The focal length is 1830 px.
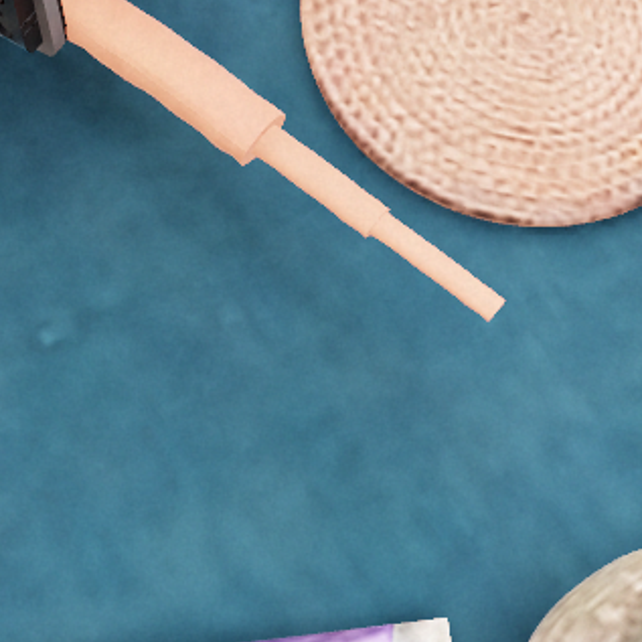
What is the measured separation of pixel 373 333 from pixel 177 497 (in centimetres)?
8.8

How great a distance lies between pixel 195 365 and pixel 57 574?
0.082m

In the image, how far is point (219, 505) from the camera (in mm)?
587

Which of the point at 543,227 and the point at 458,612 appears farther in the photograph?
the point at 543,227

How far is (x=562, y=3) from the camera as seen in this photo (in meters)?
0.670

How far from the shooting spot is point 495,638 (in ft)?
1.910

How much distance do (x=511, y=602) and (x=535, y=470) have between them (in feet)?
0.148

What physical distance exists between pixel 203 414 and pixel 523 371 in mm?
109

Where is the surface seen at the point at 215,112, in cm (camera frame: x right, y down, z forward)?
(-3.0, -5.9, 51.1)

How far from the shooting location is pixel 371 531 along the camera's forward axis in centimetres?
59.0

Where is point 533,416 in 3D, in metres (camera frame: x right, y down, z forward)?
(0.071, 0.032, 0.613)

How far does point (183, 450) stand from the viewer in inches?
23.31

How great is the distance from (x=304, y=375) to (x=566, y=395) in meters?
0.089

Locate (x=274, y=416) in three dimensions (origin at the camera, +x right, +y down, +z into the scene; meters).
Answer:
(-0.015, 0.031, 0.601)

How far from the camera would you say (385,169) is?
0.635 meters

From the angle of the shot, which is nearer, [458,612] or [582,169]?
[458,612]

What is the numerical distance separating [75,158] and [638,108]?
0.203 metres

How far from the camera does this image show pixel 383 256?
2.060 ft

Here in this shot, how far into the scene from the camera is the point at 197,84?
0.513 m

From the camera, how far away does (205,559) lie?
0.580 m
